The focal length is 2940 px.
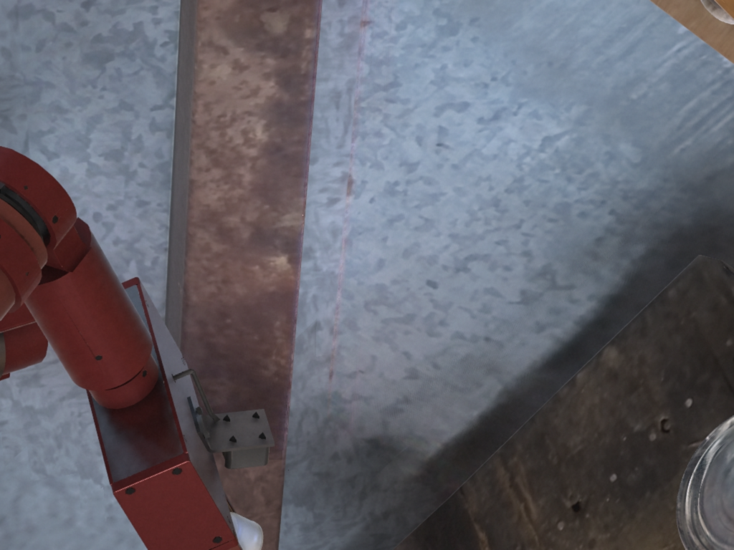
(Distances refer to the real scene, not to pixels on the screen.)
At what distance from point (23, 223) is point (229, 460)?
9.08 inches

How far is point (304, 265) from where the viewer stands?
205.5 cm

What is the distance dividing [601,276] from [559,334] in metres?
0.06

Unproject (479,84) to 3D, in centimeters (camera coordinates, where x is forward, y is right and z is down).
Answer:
(200.1, 7.7, -13.0)

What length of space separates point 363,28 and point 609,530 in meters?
0.39

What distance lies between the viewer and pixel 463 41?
1.97 metres

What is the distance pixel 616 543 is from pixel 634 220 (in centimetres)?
24.8

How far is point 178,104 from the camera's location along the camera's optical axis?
1920 millimetres

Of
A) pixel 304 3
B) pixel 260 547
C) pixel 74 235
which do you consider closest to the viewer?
pixel 74 235

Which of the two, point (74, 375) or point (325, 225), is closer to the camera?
point (74, 375)

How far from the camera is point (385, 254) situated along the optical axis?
2.07m

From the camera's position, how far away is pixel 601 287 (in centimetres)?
215.1

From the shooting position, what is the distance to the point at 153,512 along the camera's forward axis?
149.2 cm

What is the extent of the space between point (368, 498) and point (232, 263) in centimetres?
31.3

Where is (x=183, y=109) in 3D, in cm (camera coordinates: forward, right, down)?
(191.0, -11.9, -10.7)

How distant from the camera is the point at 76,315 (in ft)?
4.77

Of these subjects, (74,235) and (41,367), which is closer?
(74,235)

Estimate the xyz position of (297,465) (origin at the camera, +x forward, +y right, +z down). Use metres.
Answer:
(2.172, -0.052, 0.141)

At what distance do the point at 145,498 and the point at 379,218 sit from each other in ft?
1.96

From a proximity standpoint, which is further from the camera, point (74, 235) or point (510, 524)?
point (510, 524)

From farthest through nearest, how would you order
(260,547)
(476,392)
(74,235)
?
(476,392), (260,547), (74,235)

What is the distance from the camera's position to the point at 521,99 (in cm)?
202.2

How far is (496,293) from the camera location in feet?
6.97
